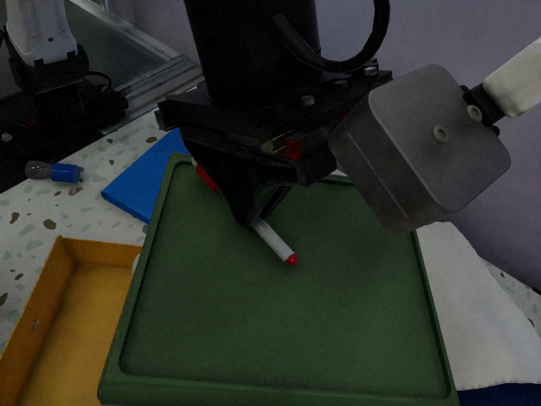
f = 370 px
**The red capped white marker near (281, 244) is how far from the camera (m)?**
0.249 meters

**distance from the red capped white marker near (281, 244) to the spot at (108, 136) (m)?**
0.474 meters

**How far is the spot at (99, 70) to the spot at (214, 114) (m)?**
0.660 meters

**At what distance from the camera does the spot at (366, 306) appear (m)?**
0.246 meters

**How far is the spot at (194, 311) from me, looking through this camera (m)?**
0.227 meters

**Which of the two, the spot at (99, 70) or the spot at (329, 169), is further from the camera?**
the spot at (99, 70)

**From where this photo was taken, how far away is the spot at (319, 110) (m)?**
0.146 meters

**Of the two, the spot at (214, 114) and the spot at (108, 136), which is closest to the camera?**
the spot at (214, 114)

